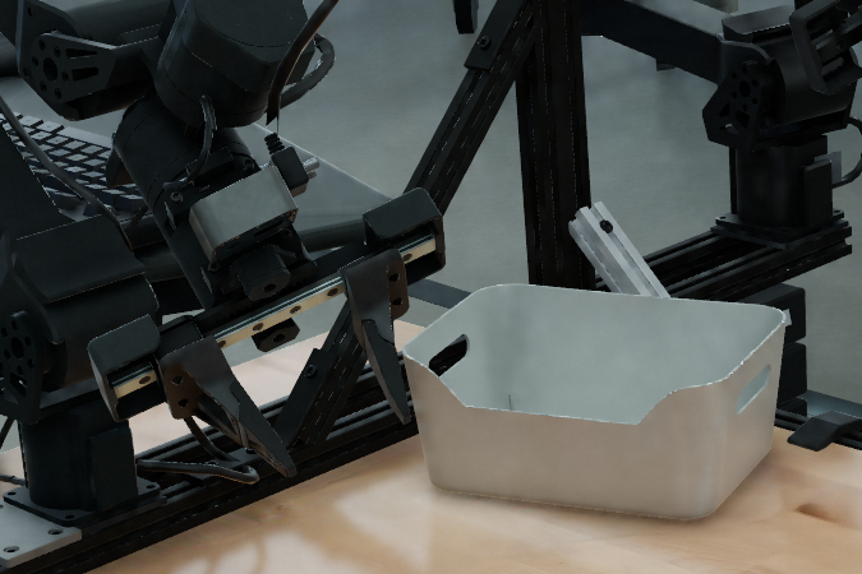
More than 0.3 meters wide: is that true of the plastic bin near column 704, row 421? No.
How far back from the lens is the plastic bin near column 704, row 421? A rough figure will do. Somewhere near 1.5 meters.
